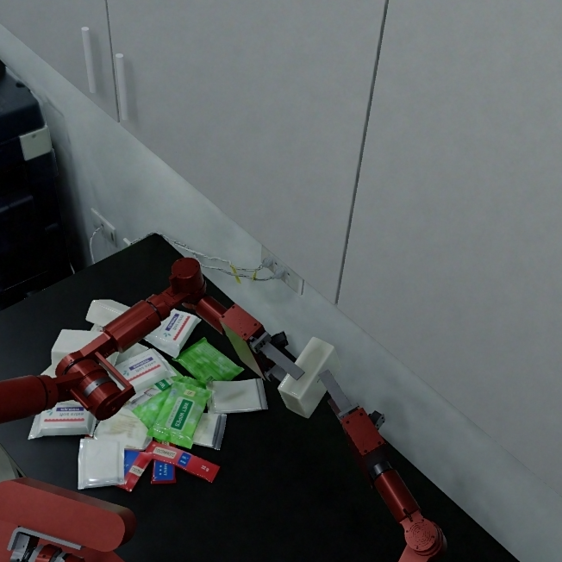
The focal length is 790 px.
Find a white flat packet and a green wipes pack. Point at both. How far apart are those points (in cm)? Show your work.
White flat packet: pixel (226, 392), depth ≈ 171.8 cm
Green wipes pack: pixel (180, 432), depth ≈ 162.9 cm
Gap in the image plane ≈ 10.5 cm
Depth gap = 171.8 - 162.9 = 8.9 cm
Distance = √(gap in the image plane² + depth gap²) = √(10.5² + 8.9²) = 13.8 cm
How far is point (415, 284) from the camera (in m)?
0.851
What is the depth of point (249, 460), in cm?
163.3
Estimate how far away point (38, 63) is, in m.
2.074
